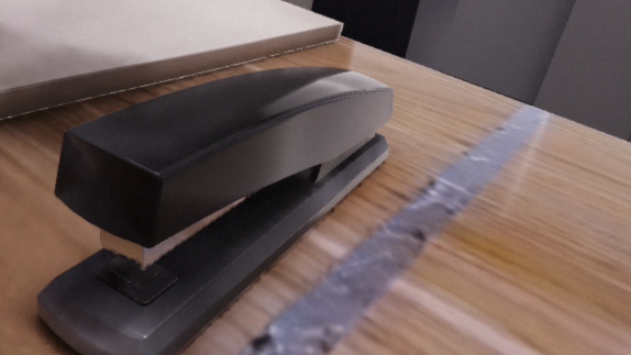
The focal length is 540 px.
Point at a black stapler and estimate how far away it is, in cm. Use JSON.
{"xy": [243, 202], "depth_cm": 18.5}
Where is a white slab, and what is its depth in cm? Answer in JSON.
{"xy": [56, 24], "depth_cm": 29.1}
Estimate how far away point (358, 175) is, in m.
0.225
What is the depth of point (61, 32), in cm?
28.3
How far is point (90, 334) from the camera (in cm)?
13.4
